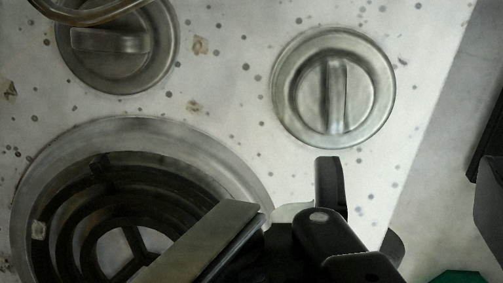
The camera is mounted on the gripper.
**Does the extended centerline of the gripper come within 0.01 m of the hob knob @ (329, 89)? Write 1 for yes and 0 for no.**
0

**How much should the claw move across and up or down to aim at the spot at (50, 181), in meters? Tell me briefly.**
Slide 0.146 m to the left and 0.037 m down.

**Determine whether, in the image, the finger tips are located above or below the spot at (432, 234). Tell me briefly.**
In the image, the finger tips are above the spot at (432, 234).

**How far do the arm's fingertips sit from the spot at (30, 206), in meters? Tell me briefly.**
The spot at (30, 206) is 0.176 m away.

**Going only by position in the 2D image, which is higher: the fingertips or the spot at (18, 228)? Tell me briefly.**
The fingertips are higher in the 2D image.

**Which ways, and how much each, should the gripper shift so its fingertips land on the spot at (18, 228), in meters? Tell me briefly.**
Move 0.165 m to the left, 0.062 m down and 0.062 m forward.

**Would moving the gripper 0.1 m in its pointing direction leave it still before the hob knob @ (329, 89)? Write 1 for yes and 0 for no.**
0

